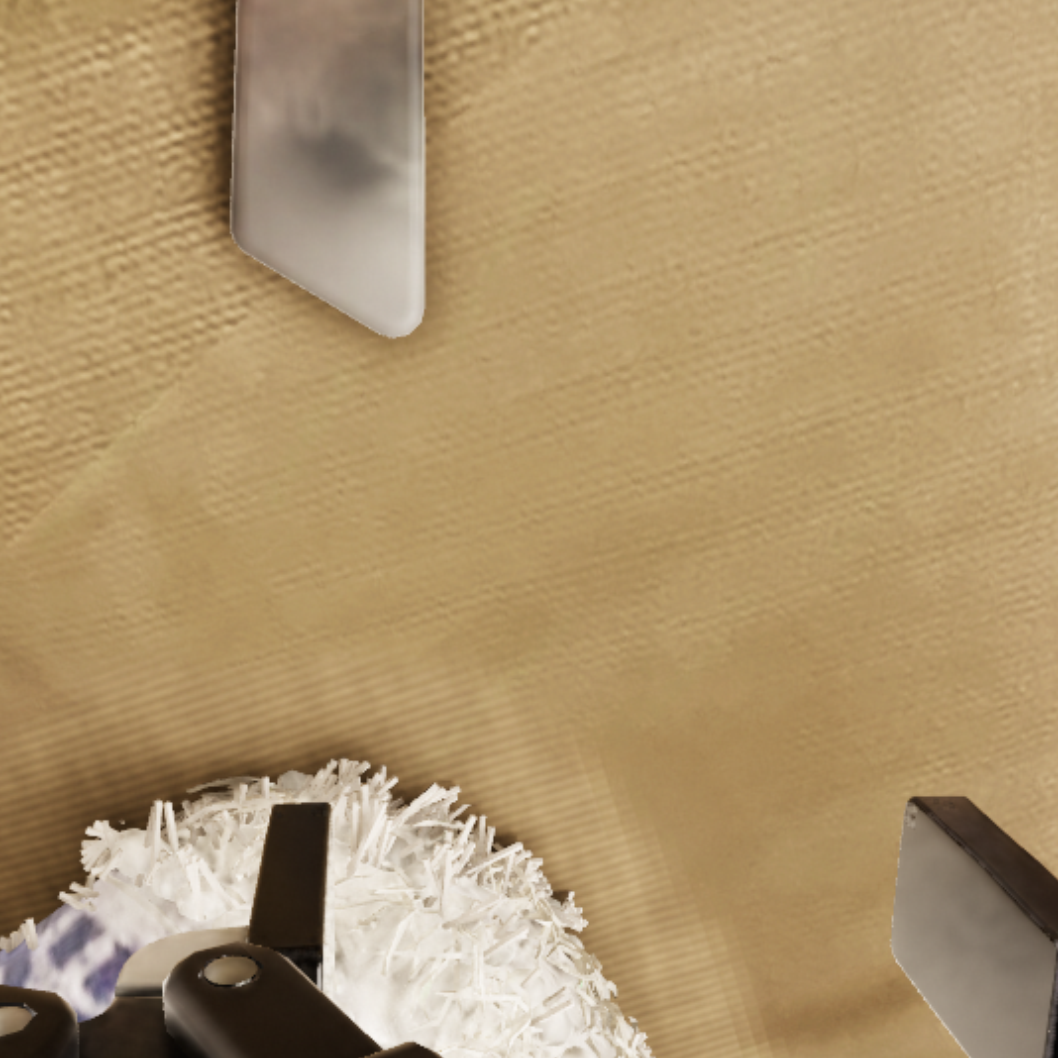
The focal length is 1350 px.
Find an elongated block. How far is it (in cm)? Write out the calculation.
Pixel: (325, 88)
Edges: (234, 103), (423, 103)
Size in pixels = 423 − 234 = 189 px
True size ≈ 4.7 cm
Distance from the camera = focal length × true size ÷ size in pixels = 1350 × 4.7 ÷ 189 = 33.6 cm
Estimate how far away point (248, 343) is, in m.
0.365
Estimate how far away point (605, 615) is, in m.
0.398
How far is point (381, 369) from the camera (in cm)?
36.9
